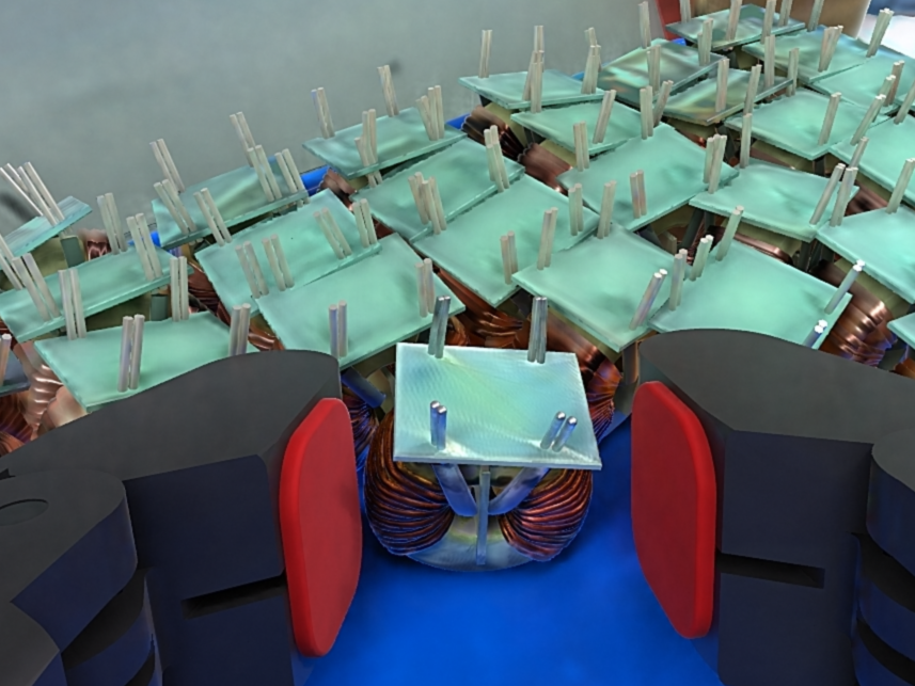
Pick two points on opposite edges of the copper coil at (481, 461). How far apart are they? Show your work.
Physical size ≈ 4.6 cm
Endpoints: (481, 571), (483, 348)
Apparent size = √((483 - 481)² + (571 - 348)²) = 223 px
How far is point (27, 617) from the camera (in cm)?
6.7
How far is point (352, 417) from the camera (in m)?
0.166
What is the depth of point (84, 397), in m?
0.132
